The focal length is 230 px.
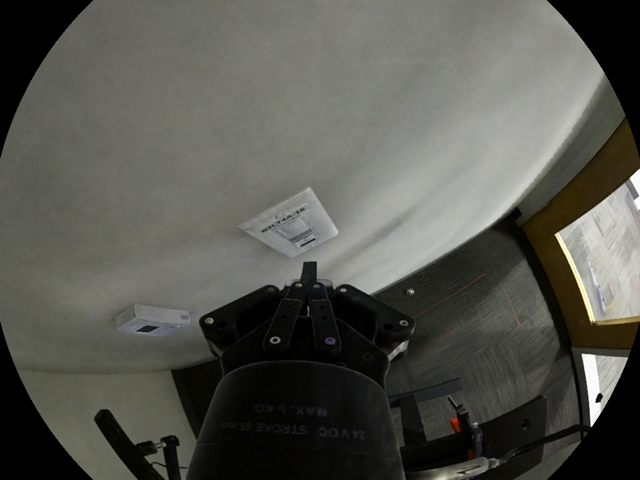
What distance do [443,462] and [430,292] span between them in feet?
3.203

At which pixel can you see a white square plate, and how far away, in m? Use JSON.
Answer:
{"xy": [292, 213], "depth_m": 0.210}

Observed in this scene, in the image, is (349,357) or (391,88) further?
(391,88)

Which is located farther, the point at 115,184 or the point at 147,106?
the point at 115,184

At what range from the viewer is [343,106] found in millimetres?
132

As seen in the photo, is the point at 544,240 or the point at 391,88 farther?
the point at 544,240

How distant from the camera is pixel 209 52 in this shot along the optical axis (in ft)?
0.234

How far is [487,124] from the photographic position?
0.658ft

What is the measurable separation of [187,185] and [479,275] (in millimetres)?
1395

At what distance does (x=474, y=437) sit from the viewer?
227 mm

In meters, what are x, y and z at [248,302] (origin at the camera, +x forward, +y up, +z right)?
(0.133, -0.039, -0.045)

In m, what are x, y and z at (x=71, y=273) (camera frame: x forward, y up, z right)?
(0.130, -0.034, -0.254)

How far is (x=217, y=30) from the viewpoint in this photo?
0.207 ft

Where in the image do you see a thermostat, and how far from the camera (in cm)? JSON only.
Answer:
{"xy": [142, 322], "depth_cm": 24.7}

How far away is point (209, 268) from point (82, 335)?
38.7cm

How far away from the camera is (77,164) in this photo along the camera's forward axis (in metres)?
0.073

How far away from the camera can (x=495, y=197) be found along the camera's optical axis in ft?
1.767

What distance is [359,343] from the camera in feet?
0.343

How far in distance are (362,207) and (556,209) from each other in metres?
1.237
